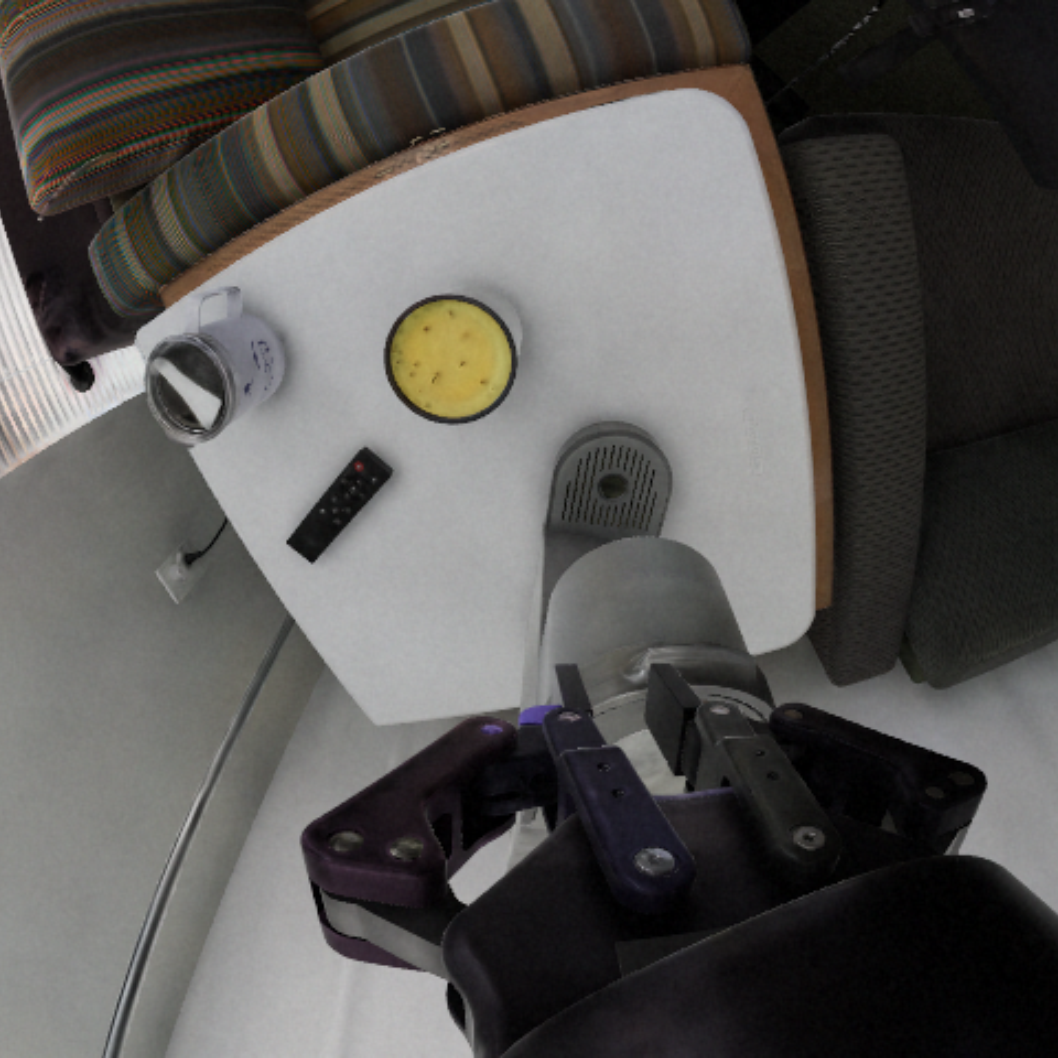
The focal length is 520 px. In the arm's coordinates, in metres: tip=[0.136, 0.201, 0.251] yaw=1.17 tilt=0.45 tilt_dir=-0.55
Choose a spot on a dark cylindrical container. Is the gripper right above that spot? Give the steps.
Dark cylindrical container: pixel (466, 375)
Going straight down, the gripper lands at: (577, 393)
Offset right in the image ~ -0.082 m
Offset up in the image ~ 0.037 m
Image right, in the arm's axes = (cos(yaw), sin(yaw)) = (cos(1.17), sin(1.17)) = (0.390, 0.921)
Image up, in the arm's axes = (-sin(yaw), cos(yaw)) = (-0.921, 0.390)
Move = offset right * image right + offset up * image up = -0.082 * (0.390, 0.921) + 0.037 * (-0.921, 0.390) = (-0.066, -0.061) m
New position = tip + move = (0.136, 0.201) + (-0.066, -0.061) = (0.070, 0.140) m
Length of the move = sqrt((-0.066)**2 + (-0.061)**2) = 0.090 m
Lined up (within 0.02 m)? 0.090 >= 0.02, so no
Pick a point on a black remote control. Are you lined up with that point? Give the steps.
Black remote control: pixel (342, 499)
Going straight down, the gripper lands at: (577, 393)
Offset right in the image ~ -0.219 m
Offset up in the image ~ -0.108 m
Image right, in the arm's axes = (cos(yaw), sin(yaw)) = (cos(1.17), sin(1.17)) = (0.390, 0.921)
Image up, in the arm's axes = (-sin(yaw), cos(yaw)) = (-0.921, 0.390)
Move = offset right * image right + offset up * image up = -0.219 * (0.390, 0.921) + (-0.108) * (-0.921, 0.390) = (0.014, -0.244) m
New position = tip + move = (0.136, 0.201) + (0.014, -0.244) = (0.150, -0.043) m
Length of the move = sqrt(0.014**2 + (-0.244)**2) = 0.244 m
Lined up (within 0.02 m)? 0.244 >= 0.02, so no
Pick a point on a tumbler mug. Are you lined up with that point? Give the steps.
Tumbler mug: pixel (256, 382)
Going straight down, the gripper lands at: (577, 393)
Offset right in the image ~ -0.264 m
Offset up in the image ~ 0.026 m
Image right, in the arm's axes = (cos(yaw), sin(yaw)) = (cos(1.17), sin(1.17)) = (0.390, 0.921)
Image up, in the arm's axes = (-sin(yaw), cos(yaw)) = (-0.921, 0.390)
Move = offset right * image right + offset up * image up = -0.264 * (0.390, 0.921) + 0.026 * (-0.921, 0.390) = (-0.127, -0.233) m
New position = tip + move = (0.136, 0.201) + (-0.127, -0.233) = (0.009, -0.032) m
Length of the move = sqrt((-0.127)**2 + (-0.233)**2) = 0.265 m
Lined up (within 0.02 m)? 0.265 >= 0.02, so no
